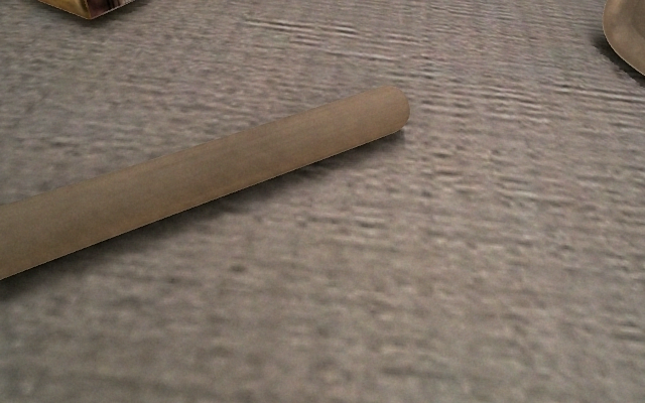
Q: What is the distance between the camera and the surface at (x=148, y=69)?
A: Looks like 156 millimetres.
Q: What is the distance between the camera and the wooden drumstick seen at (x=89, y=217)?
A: Looks like 95 millimetres.
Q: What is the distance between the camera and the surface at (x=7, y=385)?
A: Looks like 83 millimetres.
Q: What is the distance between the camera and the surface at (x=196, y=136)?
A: Looks like 135 millimetres.
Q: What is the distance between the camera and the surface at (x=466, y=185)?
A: Looks like 131 millimetres.
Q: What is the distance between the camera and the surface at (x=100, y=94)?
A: Looks like 144 millimetres.
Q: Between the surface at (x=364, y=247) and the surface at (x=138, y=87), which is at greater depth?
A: The surface at (x=138, y=87), I'd say.
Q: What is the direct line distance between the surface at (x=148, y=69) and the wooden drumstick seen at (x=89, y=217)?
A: I get 80 millimetres.
